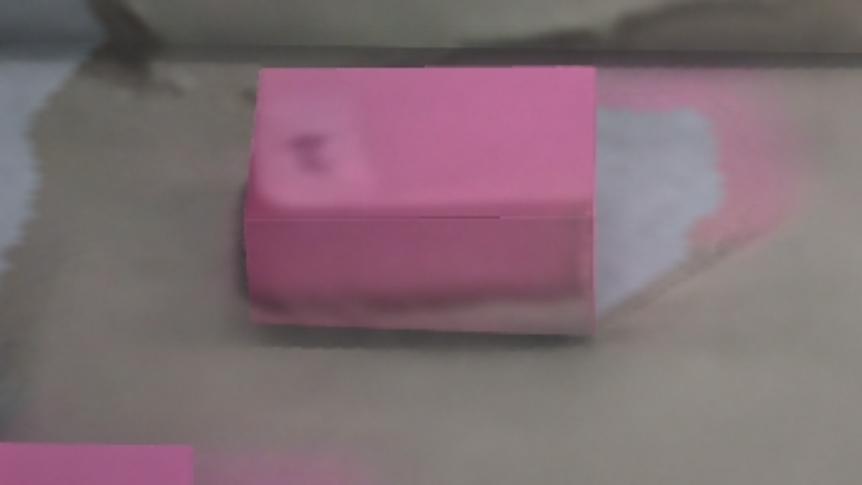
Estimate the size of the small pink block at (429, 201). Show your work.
Real size ≈ 6.2 cm
Edge pixels: (246, 201), (595, 201)
Size in pixels = 595 - 246 = 349 px
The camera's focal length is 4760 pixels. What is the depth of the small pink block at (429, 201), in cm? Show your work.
Depth = focal length × real size / size in pixels = 4760 × 6.2 / 349 = 84.6 cm
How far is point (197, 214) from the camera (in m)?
0.874
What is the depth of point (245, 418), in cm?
82.8
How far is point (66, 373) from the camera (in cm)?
83.4
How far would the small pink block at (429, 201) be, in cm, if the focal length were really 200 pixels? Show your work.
Depth = focal length × real size / size in pixels = 200 × 6.2 / 349 = 3.6 cm
